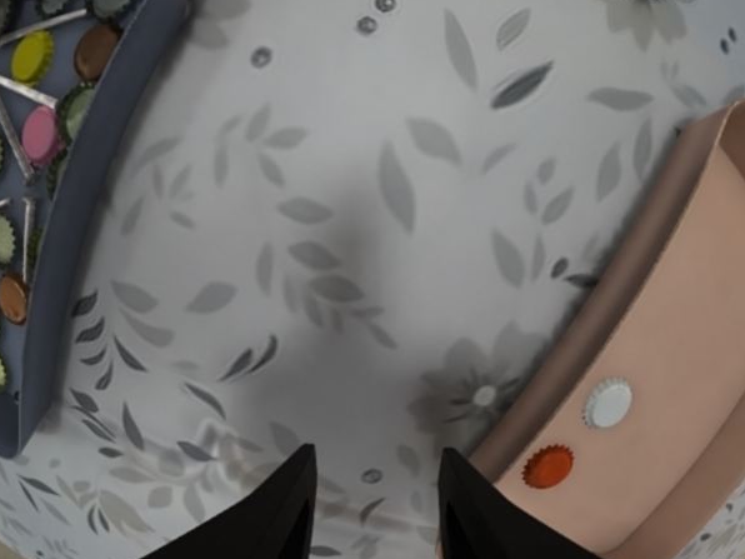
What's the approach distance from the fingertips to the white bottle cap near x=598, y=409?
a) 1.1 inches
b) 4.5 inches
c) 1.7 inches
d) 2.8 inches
d
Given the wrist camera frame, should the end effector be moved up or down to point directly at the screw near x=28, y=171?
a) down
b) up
b
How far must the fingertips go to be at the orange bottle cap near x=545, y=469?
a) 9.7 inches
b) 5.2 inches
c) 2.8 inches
b
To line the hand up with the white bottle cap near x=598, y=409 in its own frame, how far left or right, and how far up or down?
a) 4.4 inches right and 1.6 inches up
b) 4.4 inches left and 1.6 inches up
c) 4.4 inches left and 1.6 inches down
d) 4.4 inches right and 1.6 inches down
d
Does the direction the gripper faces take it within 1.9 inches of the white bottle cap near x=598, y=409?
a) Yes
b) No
b
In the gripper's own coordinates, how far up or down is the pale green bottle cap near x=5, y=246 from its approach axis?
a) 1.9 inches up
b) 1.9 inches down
a
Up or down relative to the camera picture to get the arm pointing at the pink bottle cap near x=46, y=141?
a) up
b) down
a
